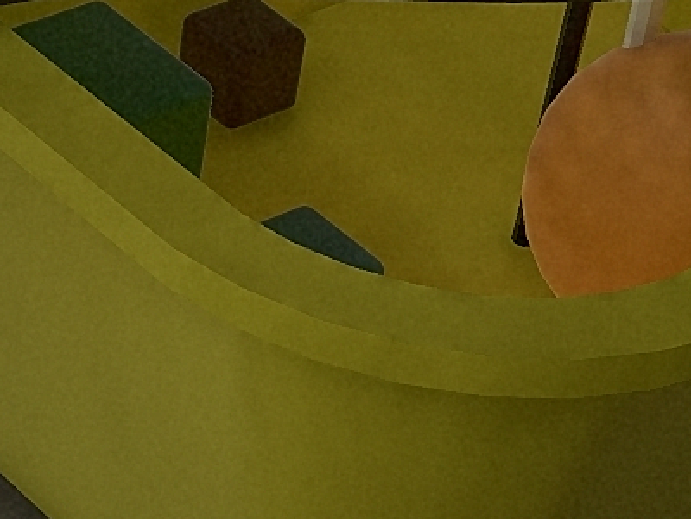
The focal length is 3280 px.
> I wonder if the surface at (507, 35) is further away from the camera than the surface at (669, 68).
Yes
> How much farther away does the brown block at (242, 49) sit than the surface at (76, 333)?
192 mm
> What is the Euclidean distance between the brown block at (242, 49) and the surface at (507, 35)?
114 mm
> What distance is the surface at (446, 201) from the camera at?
946 mm
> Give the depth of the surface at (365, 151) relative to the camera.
961 mm
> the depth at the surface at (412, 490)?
702 mm
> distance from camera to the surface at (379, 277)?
662 mm
